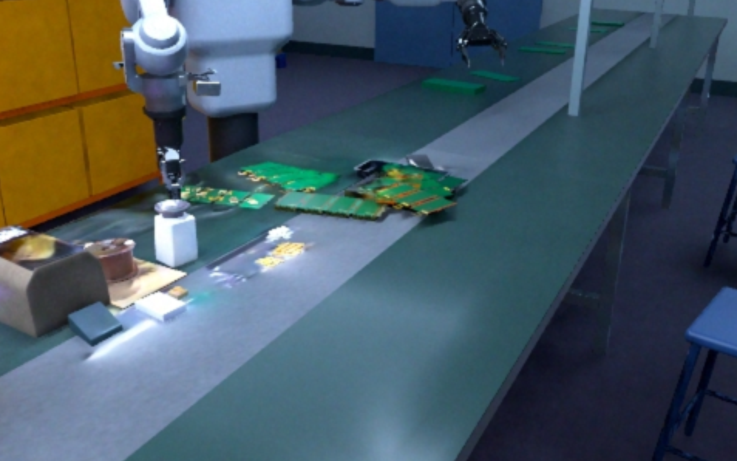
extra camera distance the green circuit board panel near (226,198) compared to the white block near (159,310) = 0.45m
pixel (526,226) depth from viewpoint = 1.37m
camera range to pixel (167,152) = 1.29m
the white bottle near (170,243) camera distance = 1.17m
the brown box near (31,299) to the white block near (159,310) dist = 0.16m
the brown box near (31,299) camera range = 0.96m
